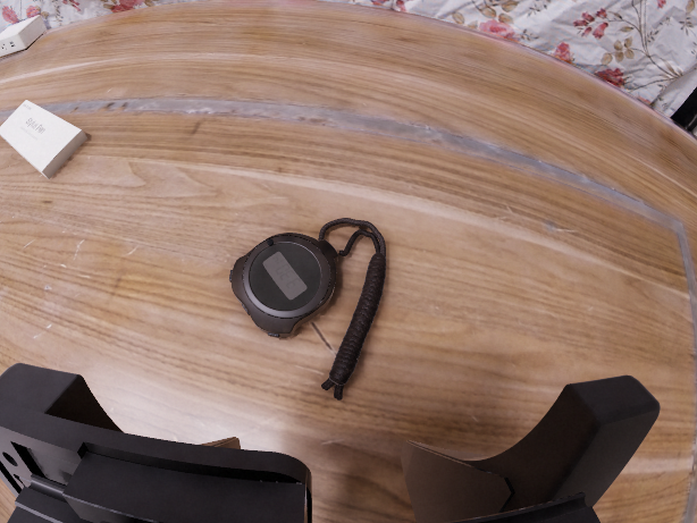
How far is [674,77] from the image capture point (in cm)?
34.8

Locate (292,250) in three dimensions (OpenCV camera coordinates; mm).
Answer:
(-36, -7, 227)

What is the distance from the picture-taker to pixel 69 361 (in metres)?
0.200

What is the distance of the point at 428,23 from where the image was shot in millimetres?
409

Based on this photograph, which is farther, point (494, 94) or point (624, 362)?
point (494, 94)

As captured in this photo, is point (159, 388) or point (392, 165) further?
point (392, 165)

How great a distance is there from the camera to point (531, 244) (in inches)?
10.39

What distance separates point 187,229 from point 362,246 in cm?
13.2

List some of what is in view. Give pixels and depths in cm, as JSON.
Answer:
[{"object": "white rectangular block", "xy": [22, 41], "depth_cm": 39.3}, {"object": "white flat long box", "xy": [40, 150], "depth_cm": 26.7}]

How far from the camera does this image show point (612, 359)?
0.741 ft

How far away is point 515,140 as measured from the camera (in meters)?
0.315

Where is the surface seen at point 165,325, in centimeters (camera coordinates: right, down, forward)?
(-12.5, 4.3, 21.9)

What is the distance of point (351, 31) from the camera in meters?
0.383

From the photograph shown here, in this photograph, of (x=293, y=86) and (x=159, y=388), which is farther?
(x=293, y=86)

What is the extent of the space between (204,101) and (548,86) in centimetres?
40.7

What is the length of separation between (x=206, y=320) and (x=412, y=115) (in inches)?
10.05

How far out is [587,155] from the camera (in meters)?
0.320

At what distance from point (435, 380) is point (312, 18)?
44.9cm
